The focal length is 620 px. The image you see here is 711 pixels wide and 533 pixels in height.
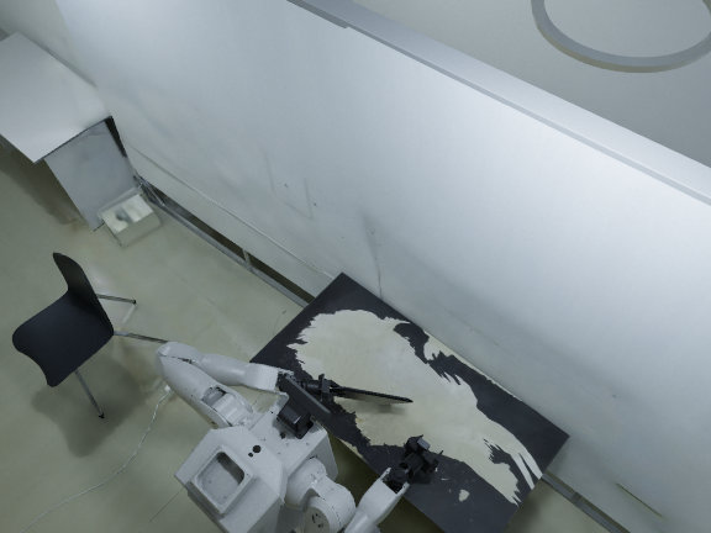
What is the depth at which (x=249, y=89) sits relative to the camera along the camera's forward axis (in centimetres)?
227.7

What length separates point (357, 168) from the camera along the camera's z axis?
7.011 ft

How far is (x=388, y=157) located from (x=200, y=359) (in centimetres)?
98.4

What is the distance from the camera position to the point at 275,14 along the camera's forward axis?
185.3cm

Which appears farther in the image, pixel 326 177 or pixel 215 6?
pixel 326 177

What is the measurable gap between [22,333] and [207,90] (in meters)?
1.627

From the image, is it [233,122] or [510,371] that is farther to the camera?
[233,122]

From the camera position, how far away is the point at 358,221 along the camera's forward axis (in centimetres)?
242.1

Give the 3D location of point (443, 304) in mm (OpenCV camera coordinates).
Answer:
(335, 143, 2352)

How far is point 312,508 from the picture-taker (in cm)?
173.0

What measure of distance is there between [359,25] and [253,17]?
0.475m

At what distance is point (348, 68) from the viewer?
1.787 meters

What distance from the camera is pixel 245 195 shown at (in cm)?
302.4

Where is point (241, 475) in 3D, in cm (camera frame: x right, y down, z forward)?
(-30.2, 55.3, 163.1)

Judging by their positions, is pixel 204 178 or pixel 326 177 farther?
pixel 204 178

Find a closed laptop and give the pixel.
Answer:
(369, 396)

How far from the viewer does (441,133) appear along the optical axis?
1.695 m

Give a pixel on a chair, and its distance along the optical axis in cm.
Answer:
[63, 347], 307.5 cm

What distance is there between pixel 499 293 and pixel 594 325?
13.00 inches
